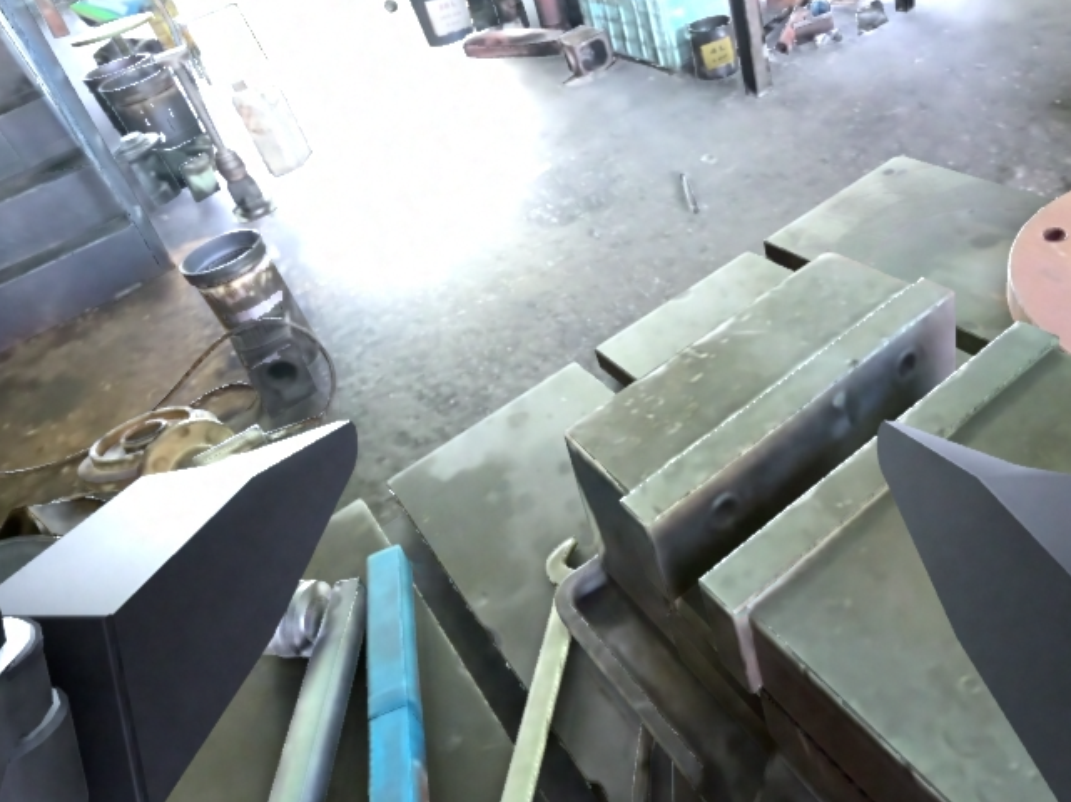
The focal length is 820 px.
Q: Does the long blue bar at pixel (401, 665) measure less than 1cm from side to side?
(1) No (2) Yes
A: (1) No
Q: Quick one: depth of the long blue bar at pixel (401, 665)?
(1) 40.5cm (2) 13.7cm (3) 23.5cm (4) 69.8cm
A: (1) 40.5cm
